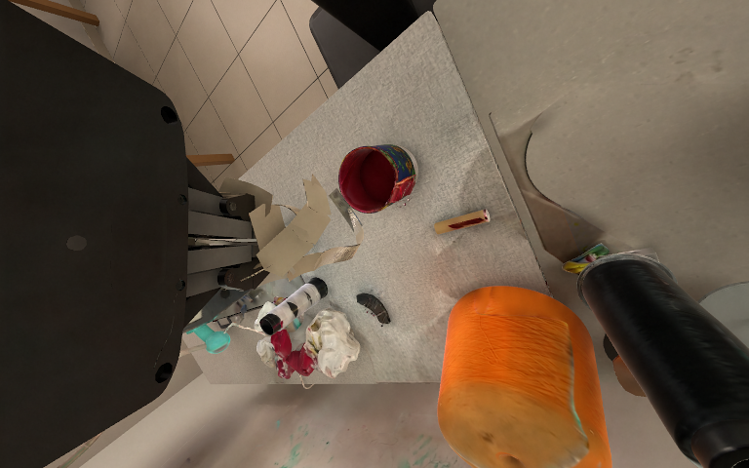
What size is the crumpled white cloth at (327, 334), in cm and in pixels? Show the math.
Actual size ≈ 10.8 cm
Opposite edges: (315, 317), (349, 363)
Size in pixels = sqrt((349 - 315)^2 + (363 - 317)^2) = 57 px
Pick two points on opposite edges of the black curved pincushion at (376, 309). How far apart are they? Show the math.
Actual size ≈ 7.6 cm
Opposite edges: (360, 293), (389, 322)
Size in pixels = sqrt((389 - 360)^2 + (322 - 293)^2) = 41 px
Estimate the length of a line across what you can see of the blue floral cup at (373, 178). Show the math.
Actual size ≈ 10.4 cm
Opposite edges: (338, 178), (417, 178)
Size in pixels = 417 - 338 = 79 px
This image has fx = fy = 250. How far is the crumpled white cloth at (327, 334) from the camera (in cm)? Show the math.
Depth = focal length * actual size / size in pixels = 250 * 10.8 / 57 = 47.4 cm
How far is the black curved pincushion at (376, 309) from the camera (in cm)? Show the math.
Depth = focal length * actual size / size in pixels = 250 * 7.6 / 41 = 46.3 cm
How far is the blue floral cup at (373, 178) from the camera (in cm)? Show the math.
Depth = focal length * actual size / size in pixels = 250 * 10.4 / 79 = 32.9 cm
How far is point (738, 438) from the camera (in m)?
0.121
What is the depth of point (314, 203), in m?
0.141
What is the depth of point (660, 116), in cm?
24.7
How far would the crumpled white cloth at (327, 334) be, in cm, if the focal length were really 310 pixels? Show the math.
Depth = focal length * actual size / size in pixels = 310 * 10.8 / 57 = 58.7 cm
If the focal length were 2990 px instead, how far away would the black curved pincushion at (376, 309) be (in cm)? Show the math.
Depth = focal length * actual size / size in pixels = 2990 * 7.6 / 41 = 554.2 cm
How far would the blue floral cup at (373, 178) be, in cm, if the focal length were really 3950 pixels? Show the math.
Depth = focal length * actual size / size in pixels = 3950 * 10.4 / 79 = 520.0 cm
